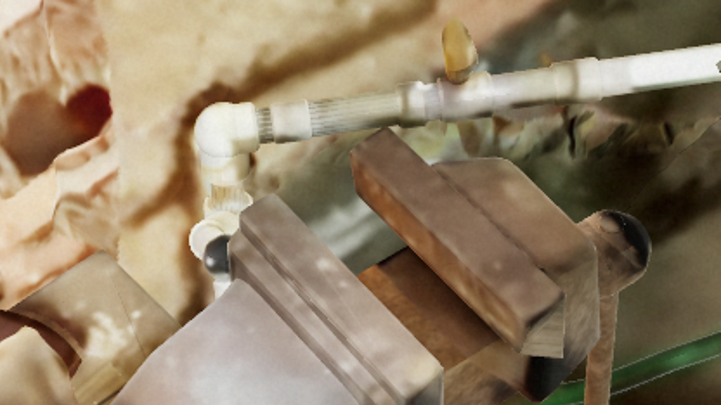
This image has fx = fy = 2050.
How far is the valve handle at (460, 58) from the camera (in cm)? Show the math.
Actual size ≈ 4.4 cm
Opposite edges: (456, 17), (463, 82)
Size in the image = sqrt((463 - 456)^2 + (82 - 17)^2) = 65 px
Depth = focal length * actual size / size in the image = 2050 * 4.4 / 65 = 138.8 cm
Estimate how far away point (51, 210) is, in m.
1.29
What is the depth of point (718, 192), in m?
1.84
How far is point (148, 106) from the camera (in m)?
1.30
